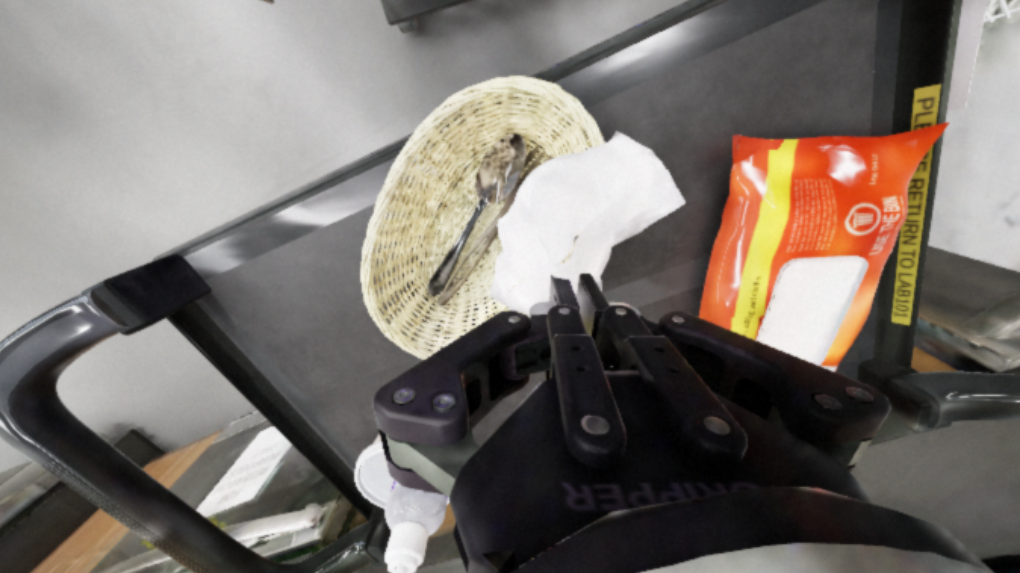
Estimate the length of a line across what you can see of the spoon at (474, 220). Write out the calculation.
Actual size ≈ 15.4 cm
Edge pixels: (438, 294), (518, 134)
Size in pixels = √((518 - 438)² + (294 - 134)²) = 179 px
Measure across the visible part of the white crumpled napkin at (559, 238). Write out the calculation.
Actual size ≈ 11.6 cm
Edge pixels: (499, 302), (646, 148)
Size in pixels = √((646 - 499)² + (302 - 148)²) = 213 px
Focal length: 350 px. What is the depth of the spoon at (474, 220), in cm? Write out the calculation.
Depth = focal length × actual size / size in pixels = 350 × 15.4 / 179 = 30.1 cm
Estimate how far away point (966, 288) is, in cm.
47.2
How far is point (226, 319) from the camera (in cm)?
35.5
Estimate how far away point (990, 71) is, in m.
0.298
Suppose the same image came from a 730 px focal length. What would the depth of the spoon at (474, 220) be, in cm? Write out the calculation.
Depth = focal length × actual size / size in pixels = 730 × 15.4 / 179 = 62.8 cm
